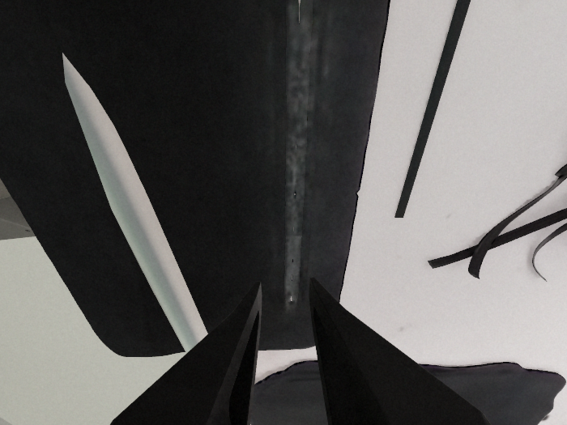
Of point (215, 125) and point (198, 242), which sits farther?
point (198, 242)

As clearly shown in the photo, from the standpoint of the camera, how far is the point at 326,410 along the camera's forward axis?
0.249 ft

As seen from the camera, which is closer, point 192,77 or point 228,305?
point 192,77

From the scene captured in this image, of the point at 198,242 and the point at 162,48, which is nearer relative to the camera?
the point at 162,48

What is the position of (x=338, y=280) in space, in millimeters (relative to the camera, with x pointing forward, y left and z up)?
(209, -61, -74)

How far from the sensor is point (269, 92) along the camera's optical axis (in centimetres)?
13.8

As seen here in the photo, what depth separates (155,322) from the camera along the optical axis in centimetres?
22.6

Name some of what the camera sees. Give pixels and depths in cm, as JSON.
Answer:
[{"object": "thin black strip", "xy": [438, 89], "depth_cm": 13.9}, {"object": "loose black strip", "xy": [560, 216], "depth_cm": 16.9}]

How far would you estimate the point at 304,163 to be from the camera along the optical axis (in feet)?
0.520

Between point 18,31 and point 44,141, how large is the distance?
6.5 centimetres

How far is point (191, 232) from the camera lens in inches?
7.18

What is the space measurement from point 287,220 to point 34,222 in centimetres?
22.7

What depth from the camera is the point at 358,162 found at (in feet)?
0.521

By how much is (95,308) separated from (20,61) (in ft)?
0.745

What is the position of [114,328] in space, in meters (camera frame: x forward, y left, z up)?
(0.226, 0.201, -0.138)

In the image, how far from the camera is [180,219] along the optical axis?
177 millimetres

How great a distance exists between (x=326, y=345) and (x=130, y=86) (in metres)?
0.201

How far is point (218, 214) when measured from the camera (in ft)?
0.576
